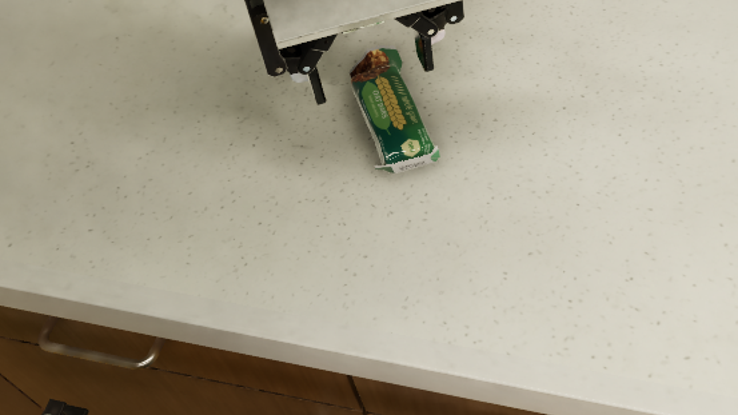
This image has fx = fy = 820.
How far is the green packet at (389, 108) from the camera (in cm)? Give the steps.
Physical size ≈ 4.3 cm
Edge pixels: (363, 116), (413, 101)
Size in pixels = √((413 - 363)² + (116 - 101)²) = 52 px
Depth = focal length × physical size / size in pixels = 820 × 4.3 / 52 = 67.8 cm
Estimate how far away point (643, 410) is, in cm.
51.0
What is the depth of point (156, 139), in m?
0.665
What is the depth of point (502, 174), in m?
0.629
